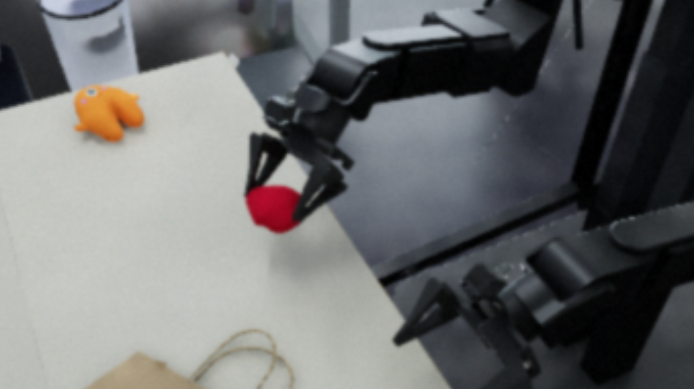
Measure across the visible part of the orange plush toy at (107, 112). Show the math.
True size ~ 10.7 cm
Endpoints: (74, 101), (142, 124)
Size in pixels = sqrt((142 - 74)**2 + (124 - 101)**2) = 72 px
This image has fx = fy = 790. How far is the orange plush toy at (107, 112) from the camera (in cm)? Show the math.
Distance from the camera = focal length * true size / size in pixels = 790 * 10.7 / 72 = 117.4 cm
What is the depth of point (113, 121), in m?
1.156
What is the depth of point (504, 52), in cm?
104.0
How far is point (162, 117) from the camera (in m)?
1.201
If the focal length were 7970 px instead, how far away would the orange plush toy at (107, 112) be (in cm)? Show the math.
Distance from the camera = focal length * true size / size in pixels = 7970 * 10.7 / 72 = 1184.4 cm
